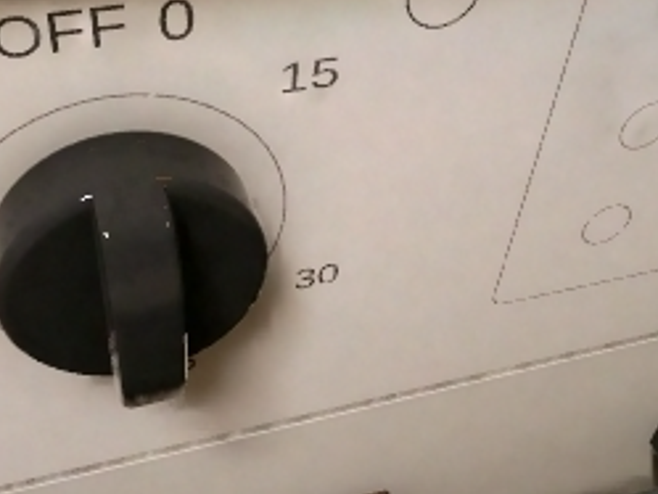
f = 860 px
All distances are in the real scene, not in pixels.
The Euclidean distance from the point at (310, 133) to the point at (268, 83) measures 12 mm.
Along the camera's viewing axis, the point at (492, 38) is 128 mm out.
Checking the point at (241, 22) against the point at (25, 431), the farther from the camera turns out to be the point at (25, 431).
